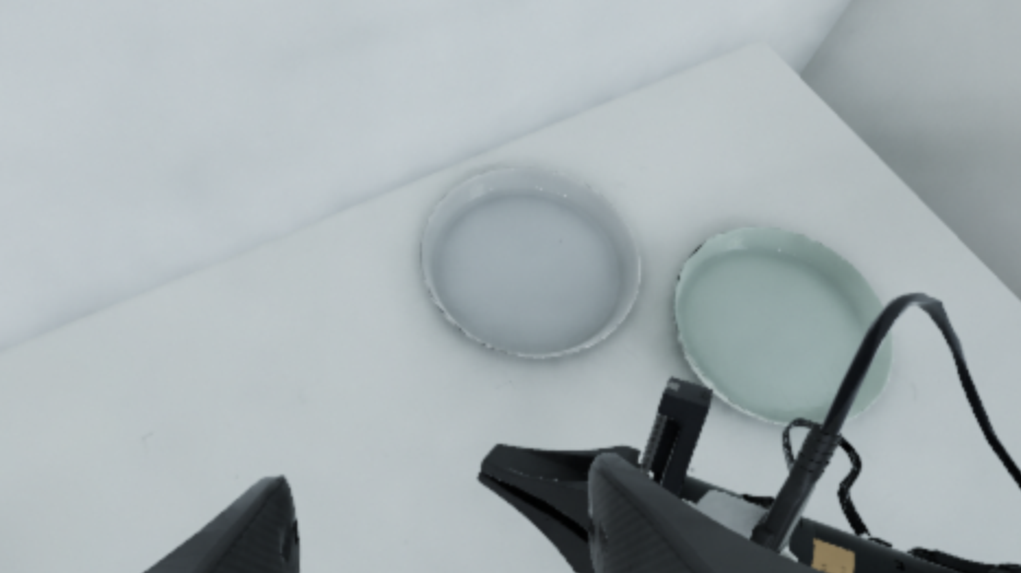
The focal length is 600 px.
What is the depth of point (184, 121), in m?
0.38
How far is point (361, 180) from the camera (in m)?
0.51
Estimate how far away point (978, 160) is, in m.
0.65
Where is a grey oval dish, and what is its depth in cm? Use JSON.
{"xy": [560, 261], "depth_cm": 52.0}
